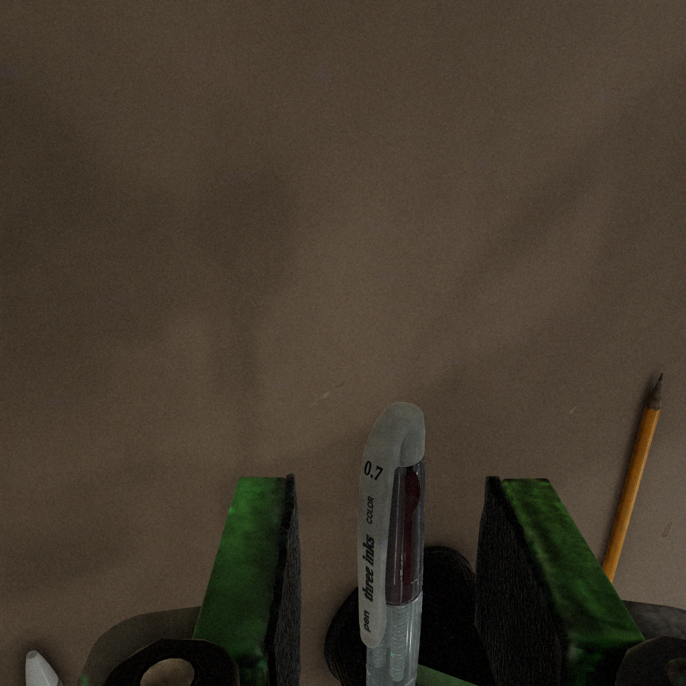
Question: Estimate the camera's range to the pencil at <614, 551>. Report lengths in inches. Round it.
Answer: approximately 15 inches

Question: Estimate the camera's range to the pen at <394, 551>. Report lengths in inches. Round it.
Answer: approximately 4 inches

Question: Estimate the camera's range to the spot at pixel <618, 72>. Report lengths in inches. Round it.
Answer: approximately 9 inches

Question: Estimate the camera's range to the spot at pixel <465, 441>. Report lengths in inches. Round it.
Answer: approximately 11 inches

